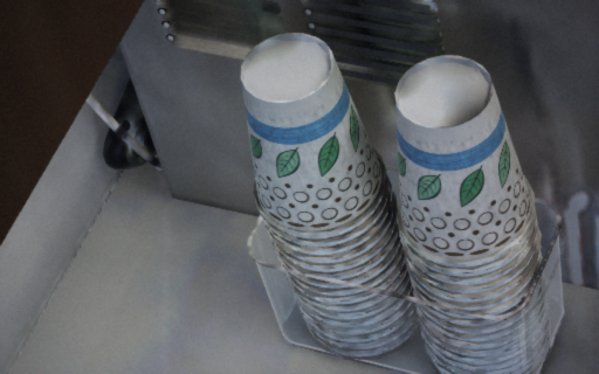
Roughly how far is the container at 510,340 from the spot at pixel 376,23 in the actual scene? ~0.23 m
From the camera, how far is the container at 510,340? ~1.37 m
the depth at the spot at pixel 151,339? ~1.52 m
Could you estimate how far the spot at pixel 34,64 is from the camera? ~0.79 m
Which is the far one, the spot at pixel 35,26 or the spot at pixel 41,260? the spot at pixel 41,260
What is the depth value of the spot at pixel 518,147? ~1.39 m
